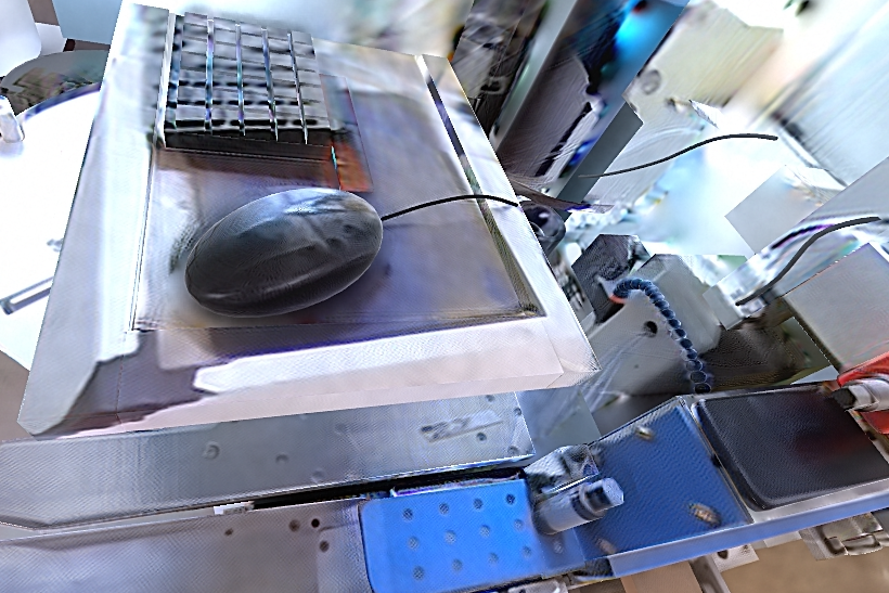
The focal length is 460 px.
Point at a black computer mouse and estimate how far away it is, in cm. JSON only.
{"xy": [272, 256], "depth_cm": 20.7}
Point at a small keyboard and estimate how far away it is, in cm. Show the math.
Pixel: (219, 103)
Edge pixels: (169, 79), (323, 92)
Apparent size = sqrt((323 - 169)^2 + (92 - 79)^2) = 155 px
Actual size ≈ 9.6 cm
Distance from the camera = focal length * actual size / apparent size = 460 * 9.6 / 155 = 28.5 cm
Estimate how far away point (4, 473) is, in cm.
39.1
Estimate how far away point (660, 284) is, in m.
0.552
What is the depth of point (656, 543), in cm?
35.1
